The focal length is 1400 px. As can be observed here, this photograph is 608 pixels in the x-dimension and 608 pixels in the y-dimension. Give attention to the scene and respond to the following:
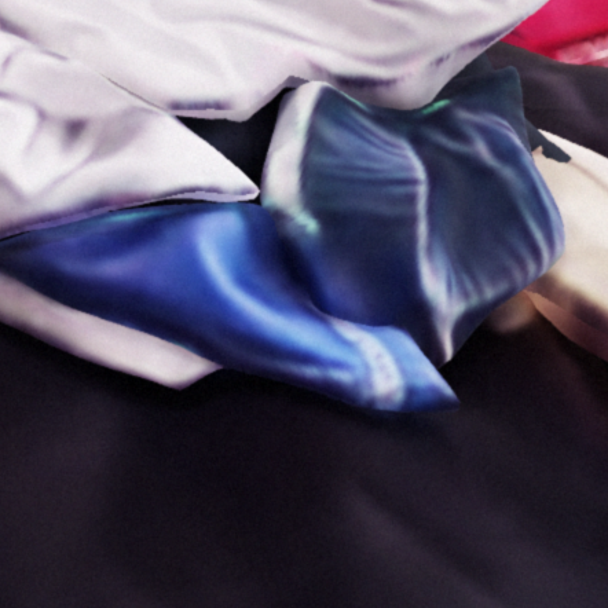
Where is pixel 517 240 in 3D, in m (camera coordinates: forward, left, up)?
(0.397, -0.059, 0.018)

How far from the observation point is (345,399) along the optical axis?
1.143ft

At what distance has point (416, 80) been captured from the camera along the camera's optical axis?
0.400m

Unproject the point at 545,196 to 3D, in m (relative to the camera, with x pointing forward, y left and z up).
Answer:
(0.403, -0.068, 0.031)

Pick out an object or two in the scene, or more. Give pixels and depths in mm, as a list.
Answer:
- dark blue garment (381, 234): 356 mm
- shiny blue cloth (161, 270): 325 mm

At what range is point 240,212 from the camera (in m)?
0.350

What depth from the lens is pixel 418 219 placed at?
35.6 centimetres

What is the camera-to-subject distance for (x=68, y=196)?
32.3 centimetres

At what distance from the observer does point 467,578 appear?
0.337m

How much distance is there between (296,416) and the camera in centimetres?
34.2

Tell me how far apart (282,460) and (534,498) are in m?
0.079

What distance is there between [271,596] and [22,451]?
6.6 cm

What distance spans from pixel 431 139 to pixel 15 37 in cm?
12.1

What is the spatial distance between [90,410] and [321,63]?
0.116 meters

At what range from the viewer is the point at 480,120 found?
15.83 inches
